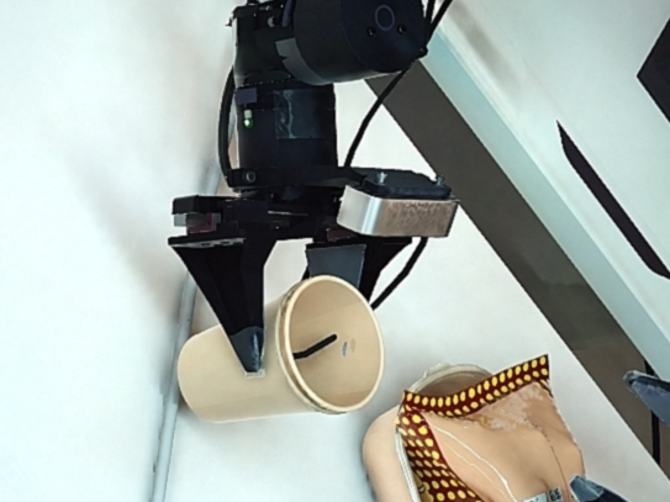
<question>What distance is the paper cup at <341, 376> from the camera at (m)?</question>
<answer>2.31 m</answer>
<question>Find the depth of the grey cable at <161, 465>. In m, please.</question>
<answer>2.33 m</answer>
<question>Can you tell how far the surface at <359, 263> is from the camera (m)?</question>
<answer>2.32 m</answer>
<question>Tell me the distance between the camera and the surface at <103, 270>. In m, please.</question>
<answer>2.34 m</answer>
<question>4 m: is the surface at <237, 275> farther than that from the camera? Return a boolean.</question>
<answer>False</answer>
<question>The surface at <506, 331> — depth (m)?</question>
<answer>2.58 m</answer>
<question>How far away from the viewer does the surface at <170, 400> sit (m)?</question>
<answer>2.35 m</answer>
<question>How far into the scene is the surface at <322, 221>, counting from the camera (m)?</question>
<answer>2.29 m</answer>
